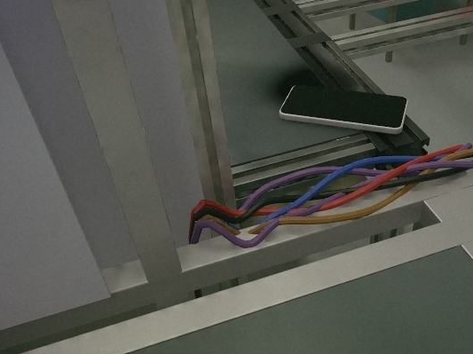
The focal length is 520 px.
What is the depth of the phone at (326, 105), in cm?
59.7
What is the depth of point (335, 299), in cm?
40.5
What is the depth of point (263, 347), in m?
0.377
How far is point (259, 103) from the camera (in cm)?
62.6
